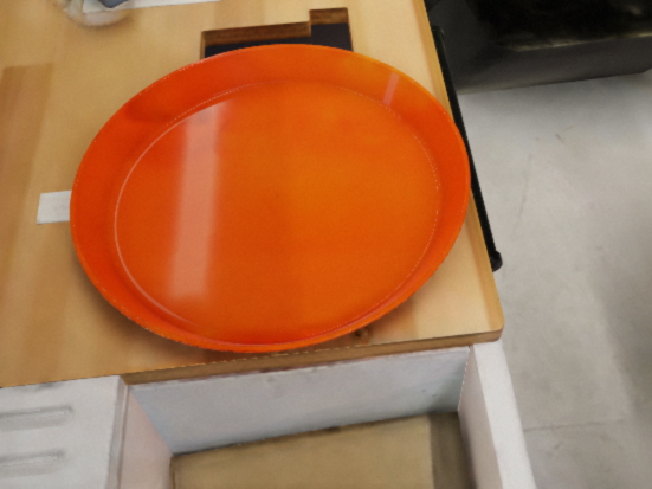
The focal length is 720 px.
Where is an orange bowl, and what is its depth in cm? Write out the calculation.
Pixel: (198, 166)
Edges: (71, 231), (469, 165)
Apparent span = √((469 - 71)² + (231 - 165)²) = 403 px
Physical span ≈ 18.5 cm
Distance = focal length · physical span / apparent span = 720 · 18.5 / 403 = 33.1 cm
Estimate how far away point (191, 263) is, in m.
0.329
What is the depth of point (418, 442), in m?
0.361
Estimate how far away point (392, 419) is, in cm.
36.7
